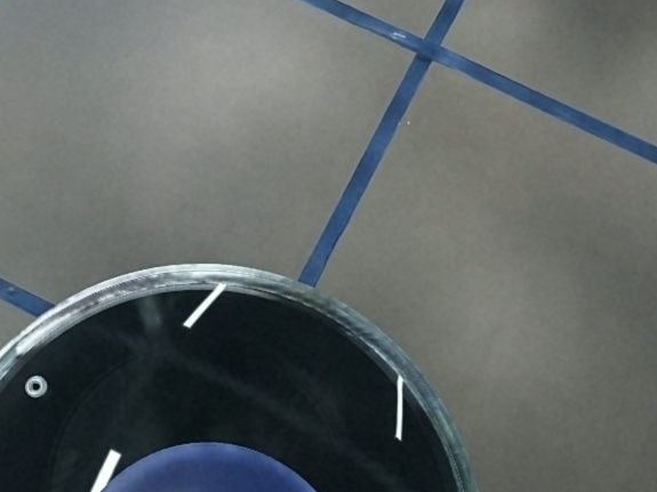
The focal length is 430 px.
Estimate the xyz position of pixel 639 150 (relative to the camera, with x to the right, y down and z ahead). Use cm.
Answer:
(15.6, -3.9, 33.9)

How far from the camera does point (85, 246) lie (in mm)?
214

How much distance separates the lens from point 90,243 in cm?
21.6

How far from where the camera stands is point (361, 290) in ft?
0.835

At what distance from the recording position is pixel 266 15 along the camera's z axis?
0.990ft

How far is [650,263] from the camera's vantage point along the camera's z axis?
0.313 metres

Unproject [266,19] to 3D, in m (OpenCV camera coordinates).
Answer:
(-0.050, -0.125, 0.300)

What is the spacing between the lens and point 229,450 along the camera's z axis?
81 mm

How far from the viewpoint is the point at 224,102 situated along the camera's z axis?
272mm

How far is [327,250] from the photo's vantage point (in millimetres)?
257

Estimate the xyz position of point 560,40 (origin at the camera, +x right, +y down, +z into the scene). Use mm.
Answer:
(114, -105, 353)

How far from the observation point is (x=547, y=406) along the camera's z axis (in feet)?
0.860
